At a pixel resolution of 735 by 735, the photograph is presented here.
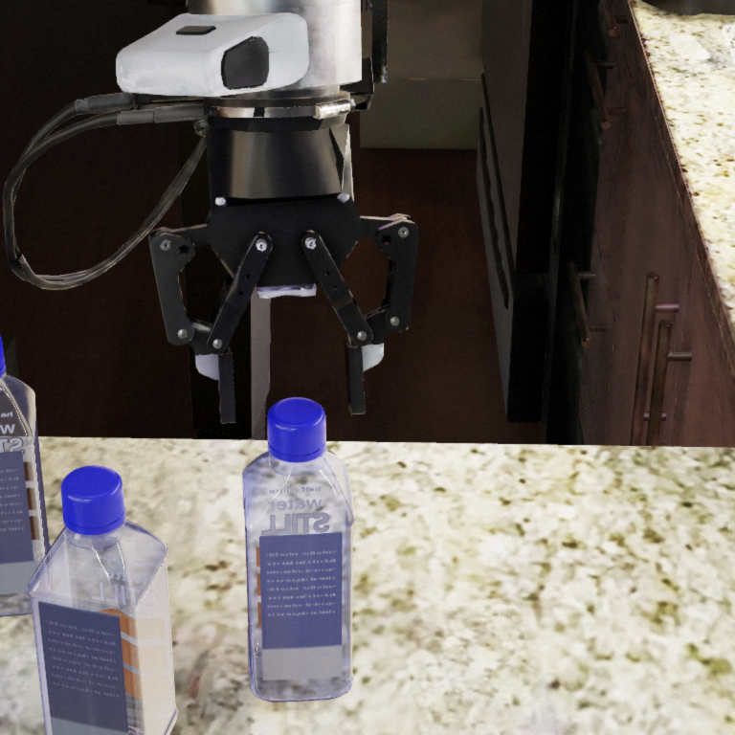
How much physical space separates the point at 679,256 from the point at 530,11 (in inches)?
24.85

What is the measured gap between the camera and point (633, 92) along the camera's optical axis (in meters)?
2.167

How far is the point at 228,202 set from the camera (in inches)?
38.95

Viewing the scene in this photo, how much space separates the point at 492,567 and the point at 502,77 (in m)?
1.646

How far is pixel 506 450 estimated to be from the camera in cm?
131.8

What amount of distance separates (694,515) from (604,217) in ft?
3.888

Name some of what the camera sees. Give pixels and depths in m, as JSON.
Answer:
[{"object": "water bottle", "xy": [81, 635], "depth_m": 0.991}]

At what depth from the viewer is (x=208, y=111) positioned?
980mm

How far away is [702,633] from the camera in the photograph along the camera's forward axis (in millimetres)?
1161

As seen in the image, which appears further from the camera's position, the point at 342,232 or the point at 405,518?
the point at 405,518

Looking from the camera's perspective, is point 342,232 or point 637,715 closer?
point 342,232

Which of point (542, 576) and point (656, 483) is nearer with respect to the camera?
point (542, 576)

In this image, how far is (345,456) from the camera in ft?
4.300

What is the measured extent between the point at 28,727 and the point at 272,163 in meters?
0.358

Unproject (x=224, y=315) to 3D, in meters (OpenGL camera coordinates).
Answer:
(-0.075, 0.027, -1.005)

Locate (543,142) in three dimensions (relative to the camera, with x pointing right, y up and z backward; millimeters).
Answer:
(224, 288, -2461)

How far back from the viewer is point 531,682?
1.123 metres

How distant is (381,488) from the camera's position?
1280 millimetres
